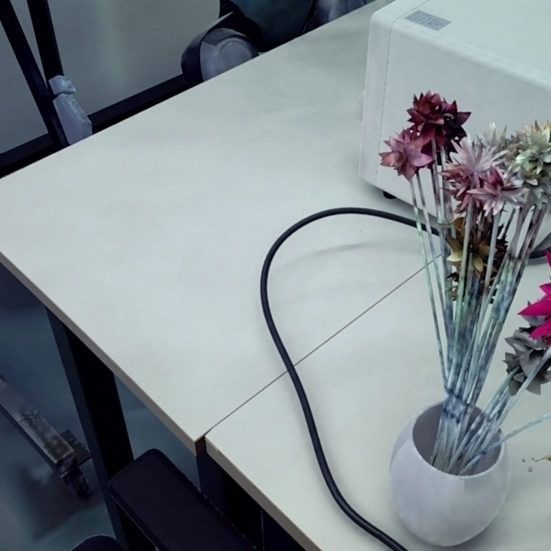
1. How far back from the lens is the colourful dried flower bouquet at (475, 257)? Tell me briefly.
Around 43.7 centimeters.
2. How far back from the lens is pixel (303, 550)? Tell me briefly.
Around 68.0 centimeters.
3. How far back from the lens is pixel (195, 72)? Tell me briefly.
Around 120.0 centimeters.
